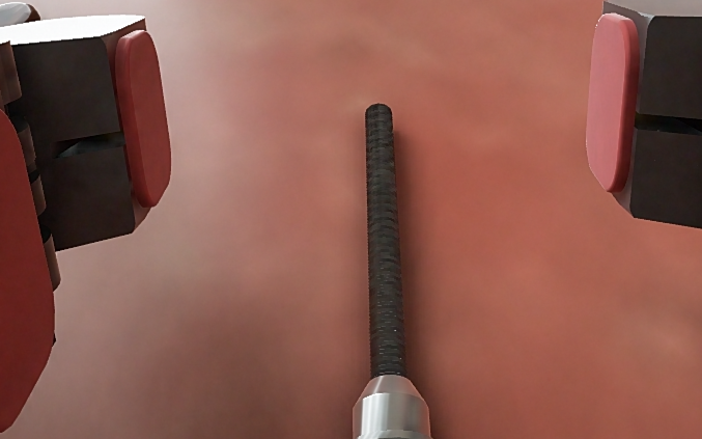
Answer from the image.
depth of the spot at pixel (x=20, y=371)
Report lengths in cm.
about 8.3 cm
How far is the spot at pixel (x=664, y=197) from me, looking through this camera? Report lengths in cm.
about 13.0 cm
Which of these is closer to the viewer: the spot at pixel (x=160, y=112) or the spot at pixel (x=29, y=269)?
the spot at pixel (x=29, y=269)
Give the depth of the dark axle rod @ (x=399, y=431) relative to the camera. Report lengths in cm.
about 14.1 cm
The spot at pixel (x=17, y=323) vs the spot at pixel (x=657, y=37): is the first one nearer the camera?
yes
